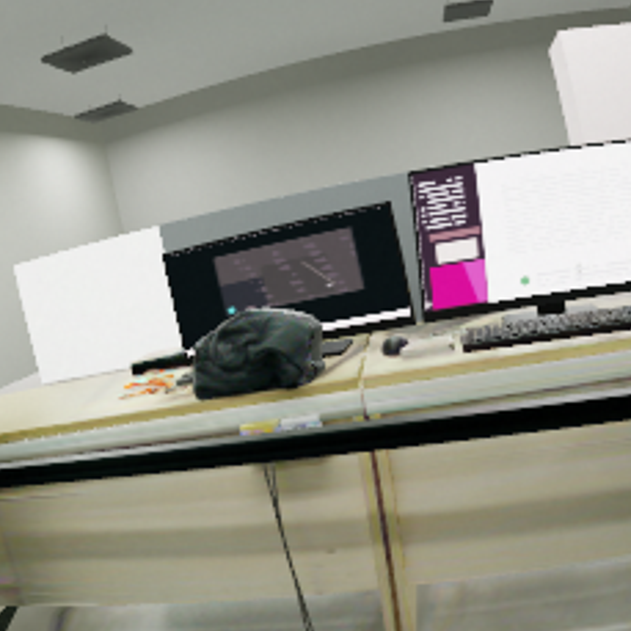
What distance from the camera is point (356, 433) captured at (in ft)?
3.298

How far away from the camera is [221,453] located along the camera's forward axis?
1.053 meters

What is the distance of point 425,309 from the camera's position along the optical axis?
161.2 centimetres

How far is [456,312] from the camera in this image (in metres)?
1.602

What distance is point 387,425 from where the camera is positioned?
995 millimetres
